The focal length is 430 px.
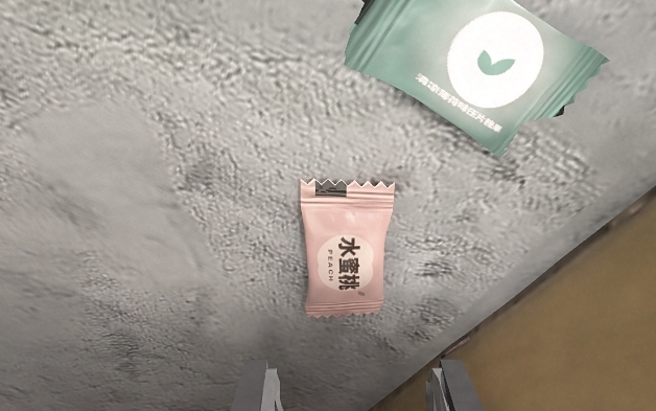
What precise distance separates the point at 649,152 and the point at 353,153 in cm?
6.7

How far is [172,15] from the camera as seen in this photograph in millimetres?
80

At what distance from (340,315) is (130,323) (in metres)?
0.067

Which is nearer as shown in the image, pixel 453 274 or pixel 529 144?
pixel 529 144

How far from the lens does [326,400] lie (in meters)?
0.168

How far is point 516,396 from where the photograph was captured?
0.110 metres

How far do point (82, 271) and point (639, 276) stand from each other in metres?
0.142

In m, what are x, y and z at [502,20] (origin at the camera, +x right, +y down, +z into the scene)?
(0.032, -0.033, 0.077)

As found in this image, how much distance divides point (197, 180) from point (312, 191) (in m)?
0.028

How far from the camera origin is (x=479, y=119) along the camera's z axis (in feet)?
0.291

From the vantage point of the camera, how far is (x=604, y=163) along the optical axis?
0.099 metres

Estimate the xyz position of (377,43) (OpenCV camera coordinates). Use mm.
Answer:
(9, -31, 80)

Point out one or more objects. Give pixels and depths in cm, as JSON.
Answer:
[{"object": "green candy packet", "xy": [457, 60], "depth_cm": 8.0}, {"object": "pink small snack packet", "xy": [347, 264], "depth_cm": 11.4}]

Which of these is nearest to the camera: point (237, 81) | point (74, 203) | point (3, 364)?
point (237, 81)

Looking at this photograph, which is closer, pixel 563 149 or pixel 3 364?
pixel 563 149

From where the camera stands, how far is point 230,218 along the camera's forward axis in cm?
11.1

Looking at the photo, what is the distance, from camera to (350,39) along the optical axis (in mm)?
82

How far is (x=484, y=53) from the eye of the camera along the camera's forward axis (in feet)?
0.262
